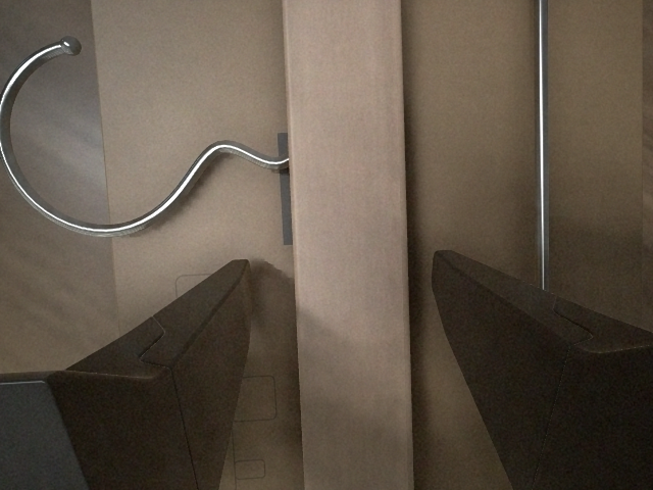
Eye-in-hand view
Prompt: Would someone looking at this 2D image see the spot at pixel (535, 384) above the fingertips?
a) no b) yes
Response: a

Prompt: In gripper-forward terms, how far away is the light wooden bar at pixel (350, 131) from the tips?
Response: 0.6 centimetres.

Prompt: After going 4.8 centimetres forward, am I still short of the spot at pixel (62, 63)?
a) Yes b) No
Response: a

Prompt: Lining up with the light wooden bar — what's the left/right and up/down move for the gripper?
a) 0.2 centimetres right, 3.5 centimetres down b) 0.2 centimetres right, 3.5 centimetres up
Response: b

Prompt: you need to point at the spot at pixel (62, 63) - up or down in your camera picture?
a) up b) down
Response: a

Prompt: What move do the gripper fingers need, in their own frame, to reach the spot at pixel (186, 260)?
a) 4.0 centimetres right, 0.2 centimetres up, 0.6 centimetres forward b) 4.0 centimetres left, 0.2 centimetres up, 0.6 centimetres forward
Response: b

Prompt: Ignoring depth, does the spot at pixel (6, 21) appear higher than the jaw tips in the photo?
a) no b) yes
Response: b

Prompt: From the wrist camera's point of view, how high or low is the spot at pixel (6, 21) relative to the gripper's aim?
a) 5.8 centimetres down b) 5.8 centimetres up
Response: b

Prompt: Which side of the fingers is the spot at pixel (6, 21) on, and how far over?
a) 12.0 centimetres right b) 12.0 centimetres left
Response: b

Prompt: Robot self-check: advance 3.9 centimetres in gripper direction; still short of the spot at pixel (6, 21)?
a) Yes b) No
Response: a

